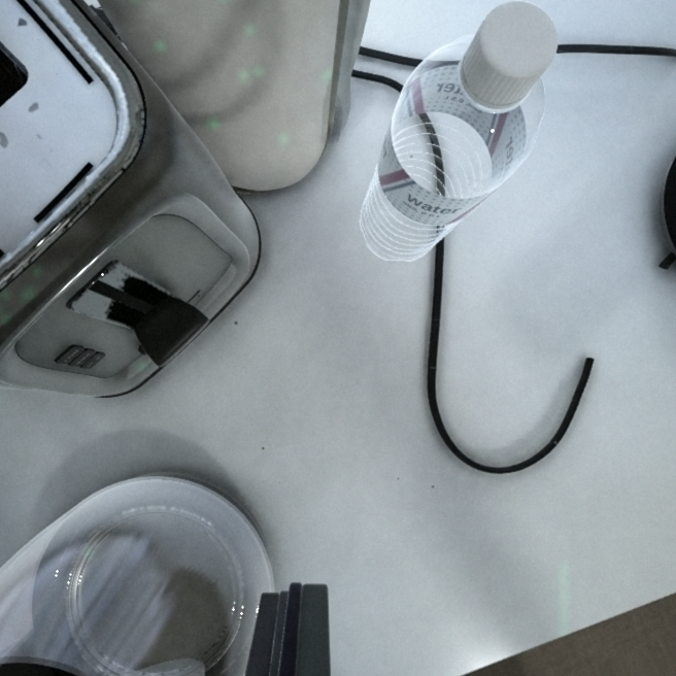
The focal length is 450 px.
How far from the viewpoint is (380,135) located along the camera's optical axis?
1.148ft

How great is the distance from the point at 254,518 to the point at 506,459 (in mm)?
193

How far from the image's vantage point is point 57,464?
0.315 meters

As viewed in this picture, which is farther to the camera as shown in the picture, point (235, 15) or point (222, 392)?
point (222, 392)

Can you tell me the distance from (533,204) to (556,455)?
19.4cm

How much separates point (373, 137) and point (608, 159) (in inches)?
7.33

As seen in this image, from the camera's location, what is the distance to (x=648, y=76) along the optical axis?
1.212 ft

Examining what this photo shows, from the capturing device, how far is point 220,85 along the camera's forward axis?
20.3cm

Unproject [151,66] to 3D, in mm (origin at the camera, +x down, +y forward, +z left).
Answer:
(-126, 206, 87)

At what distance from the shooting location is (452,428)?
1.111ft

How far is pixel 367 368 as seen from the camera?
337mm

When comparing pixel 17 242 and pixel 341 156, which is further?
pixel 341 156

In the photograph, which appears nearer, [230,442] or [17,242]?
[17,242]

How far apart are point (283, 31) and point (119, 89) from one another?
0.233ft

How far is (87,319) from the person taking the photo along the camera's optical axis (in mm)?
197

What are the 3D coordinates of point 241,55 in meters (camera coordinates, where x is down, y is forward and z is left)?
(-0.116, 0.184, 0.040)

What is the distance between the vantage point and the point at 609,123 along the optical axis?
364mm
